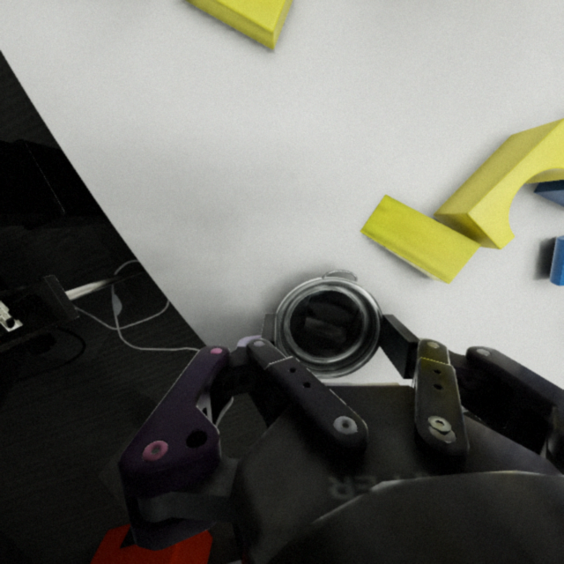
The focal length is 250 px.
Question: Which is nearer to the camera, would you say: point x=13, y=476 or the yellow block at x=398, y=235?
Answer: Closer: the yellow block at x=398, y=235

Question: Tell me how far into the scene point x=233, y=435 sits, measured from the camera. Use millimeters.
Answer: Maybe 1126 millimeters.

Question: Please tell me the depth of point x=26, y=373 as seen from the camera. Use millimeters.
Answer: 1050 millimeters, roughly.

